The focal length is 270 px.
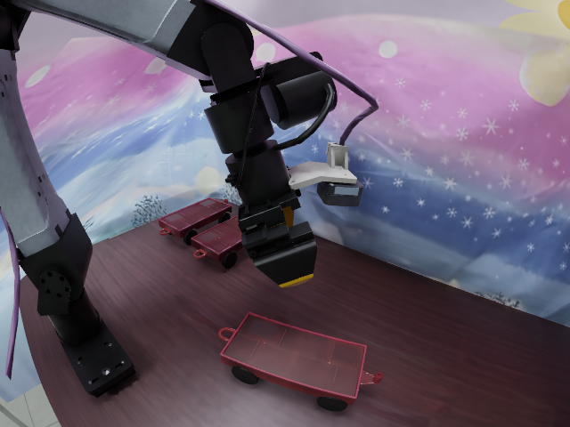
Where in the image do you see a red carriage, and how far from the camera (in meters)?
(332,360), 0.261 meters

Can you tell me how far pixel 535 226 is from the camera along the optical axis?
306mm

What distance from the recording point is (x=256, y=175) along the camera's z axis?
25.3 centimetres

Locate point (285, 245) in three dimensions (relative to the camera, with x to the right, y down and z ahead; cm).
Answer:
(0.0, 2.9, 24.5)

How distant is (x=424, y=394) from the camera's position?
25.1 centimetres

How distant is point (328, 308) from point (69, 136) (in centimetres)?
56.5

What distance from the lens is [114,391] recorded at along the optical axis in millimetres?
223

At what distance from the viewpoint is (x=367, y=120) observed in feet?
1.252

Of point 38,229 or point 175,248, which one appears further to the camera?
point 175,248

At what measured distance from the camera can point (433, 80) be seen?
29.6 cm

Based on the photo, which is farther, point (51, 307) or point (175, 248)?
point (175, 248)

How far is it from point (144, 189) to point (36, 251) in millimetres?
391

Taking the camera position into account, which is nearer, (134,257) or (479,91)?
(479,91)

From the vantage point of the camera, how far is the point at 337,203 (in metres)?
0.276

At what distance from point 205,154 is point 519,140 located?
2.107 ft

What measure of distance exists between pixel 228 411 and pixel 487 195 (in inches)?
16.83

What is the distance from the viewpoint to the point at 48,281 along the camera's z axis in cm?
18.8

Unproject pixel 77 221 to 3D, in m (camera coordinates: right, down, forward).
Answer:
(-0.230, 0.009, 0.242)
